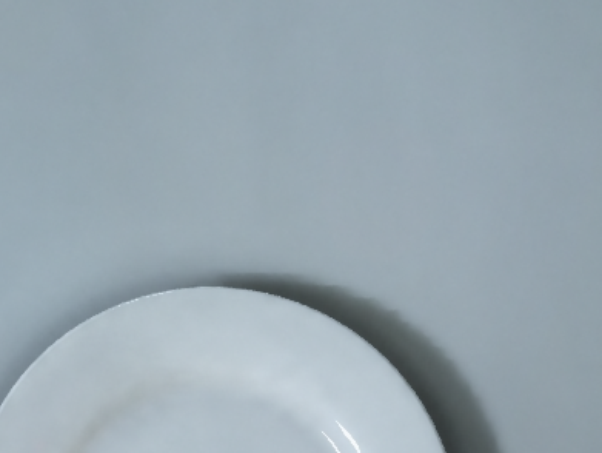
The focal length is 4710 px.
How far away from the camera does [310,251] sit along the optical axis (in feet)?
6.099

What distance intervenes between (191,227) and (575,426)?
0.170 m

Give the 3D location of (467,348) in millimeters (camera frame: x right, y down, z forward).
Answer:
(65, 48, 1853)

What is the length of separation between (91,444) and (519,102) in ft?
0.734

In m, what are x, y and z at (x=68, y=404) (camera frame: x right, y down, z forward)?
(-0.090, 0.069, 1.818)

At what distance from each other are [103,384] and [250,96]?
0.448 feet

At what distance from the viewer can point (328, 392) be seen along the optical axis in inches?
72.00

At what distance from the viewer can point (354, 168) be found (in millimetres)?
1870

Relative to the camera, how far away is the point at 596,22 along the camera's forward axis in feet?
6.220

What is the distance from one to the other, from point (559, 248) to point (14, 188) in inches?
8.55

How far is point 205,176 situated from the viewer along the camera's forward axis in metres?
1.864

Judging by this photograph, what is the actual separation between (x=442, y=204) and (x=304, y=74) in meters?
0.076

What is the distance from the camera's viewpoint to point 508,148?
1.878 m

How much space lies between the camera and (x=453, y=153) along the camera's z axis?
187.5 centimetres

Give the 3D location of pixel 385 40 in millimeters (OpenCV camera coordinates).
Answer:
(34, -74, 1887)

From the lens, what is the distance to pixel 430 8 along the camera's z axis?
6.207 feet

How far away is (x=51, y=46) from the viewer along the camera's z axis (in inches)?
73.80
